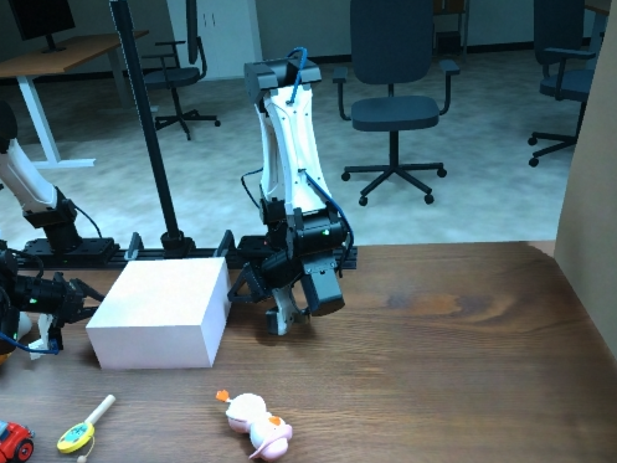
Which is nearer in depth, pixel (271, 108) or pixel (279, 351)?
pixel (271, 108)
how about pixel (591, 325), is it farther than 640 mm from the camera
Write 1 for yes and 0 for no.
1
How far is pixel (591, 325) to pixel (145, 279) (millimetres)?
762
